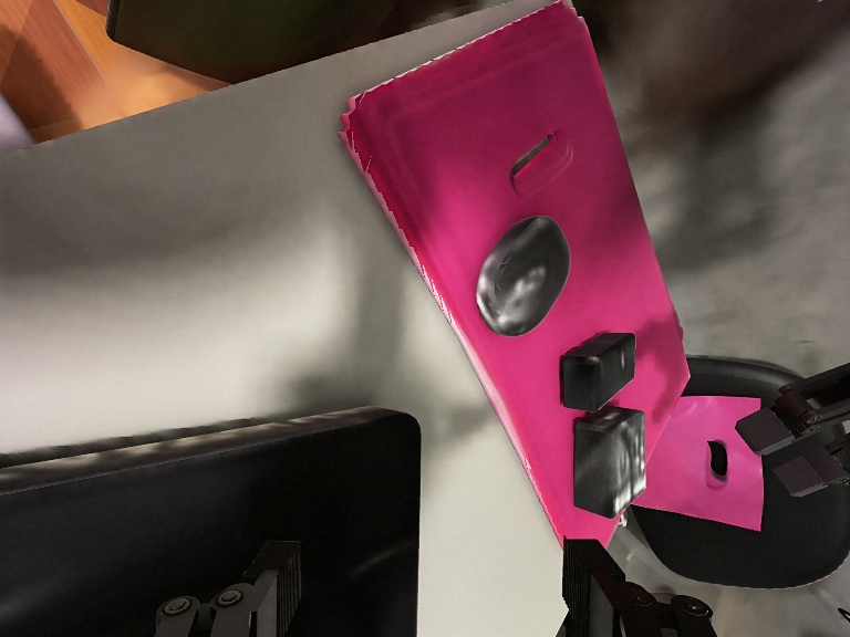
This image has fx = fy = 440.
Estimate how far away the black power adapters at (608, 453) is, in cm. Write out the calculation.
Physical span ≈ 13.0 cm
Opposite edges: (597, 337), (615, 517)
Span in pixels = √((615 − 597)² + (517 − 337)²) = 181 px
Distance = focal length × physical span ÷ span in pixels = 440 × 13.0 ÷ 181 = 31.6 cm
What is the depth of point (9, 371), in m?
0.144
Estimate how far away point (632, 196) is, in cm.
41.4
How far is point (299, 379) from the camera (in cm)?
20.8
